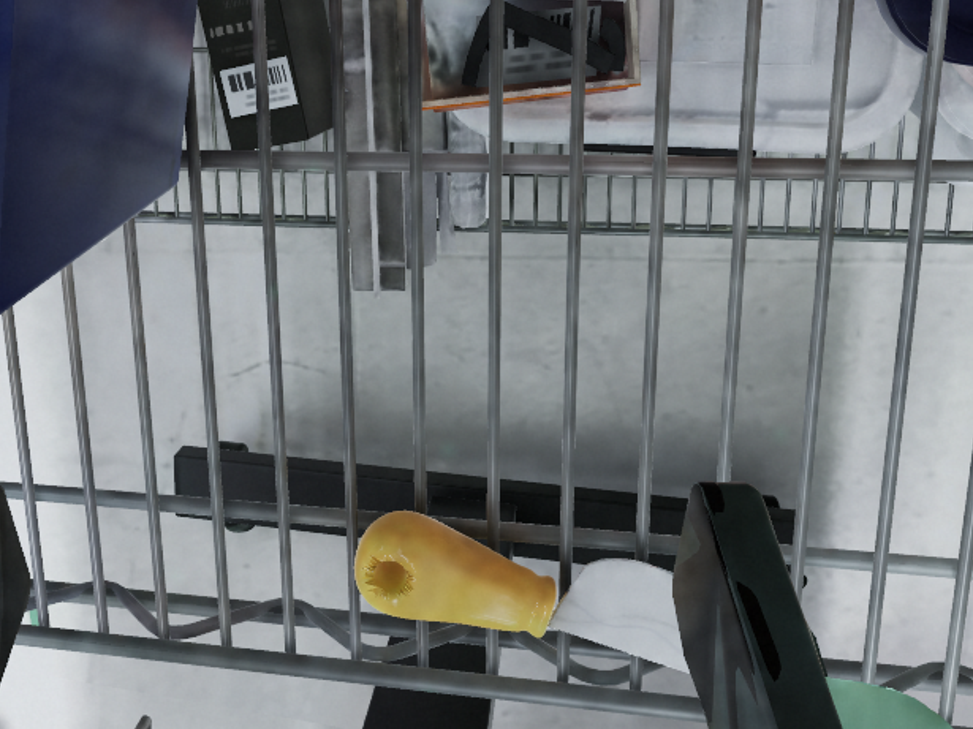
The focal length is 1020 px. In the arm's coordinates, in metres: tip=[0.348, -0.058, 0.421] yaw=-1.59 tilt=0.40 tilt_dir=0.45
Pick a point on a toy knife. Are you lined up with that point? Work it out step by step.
Toy knife: at (431, 579)
Going straight down, the gripper lands at: (538, 99)
Error right in the image ≈ -0.005 m
Error up in the image ≈ -0.086 m
Image right, in the arm's axes = (cos(yaw), sin(yaw)) = (cos(-1.59), sin(-1.59)) = (-0.019, -1.000)
Image up, in the arm's axes = (-sin(yaw), cos(yaw)) = (1.000, -0.019)
Move = error right × image right + error up × image up = -0.005 × (-0.019, -1.000) + (-0.086) × (1.000, -0.019) = (-0.086, 0.007) m
Goal = tip + move = (0.348, -0.058) + (-0.086, 0.007) = (0.262, -0.051) m
Length of the move = √((-0.086)² + 0.007²) = 0.086 m
Lined up (within 0.02 m)? 0.086 ≥ 0.02, so no
